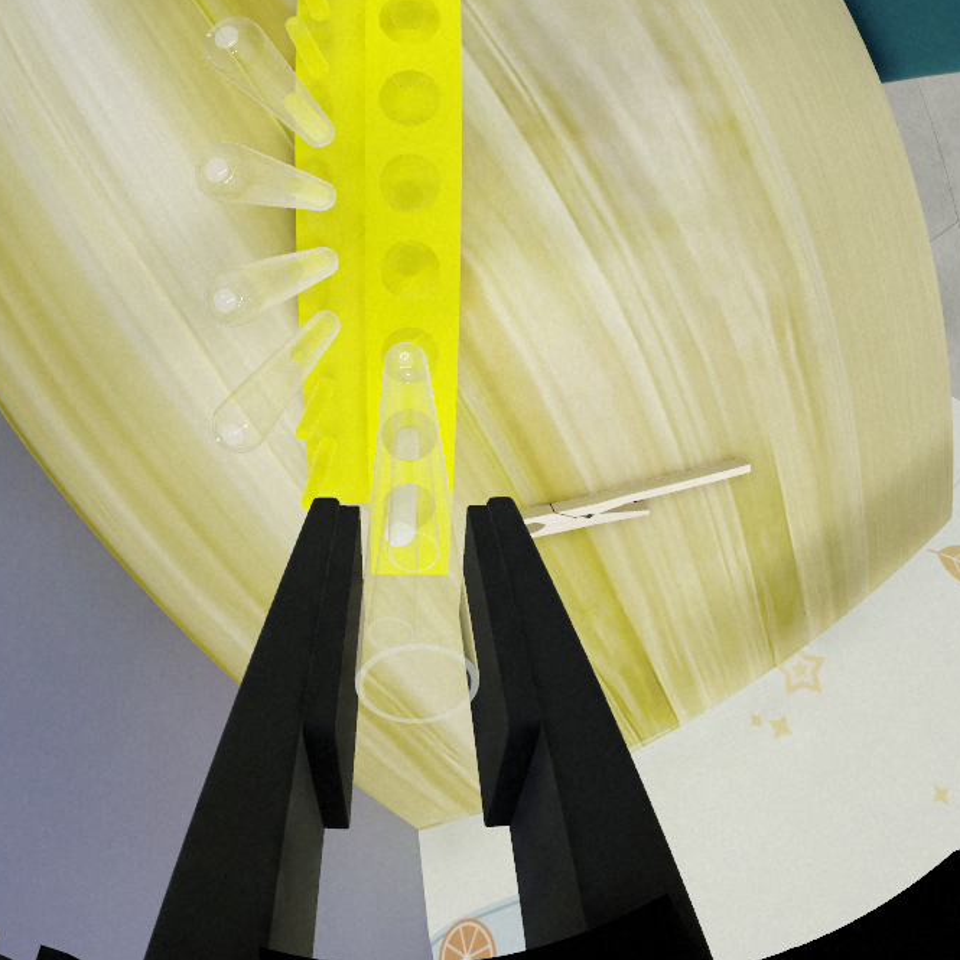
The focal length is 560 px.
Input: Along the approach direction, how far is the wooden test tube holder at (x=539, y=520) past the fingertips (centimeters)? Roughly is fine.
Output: 20 cm
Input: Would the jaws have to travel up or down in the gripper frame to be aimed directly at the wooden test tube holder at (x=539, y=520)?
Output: down
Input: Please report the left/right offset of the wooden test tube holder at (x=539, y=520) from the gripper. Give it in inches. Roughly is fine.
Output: 3 in to the right
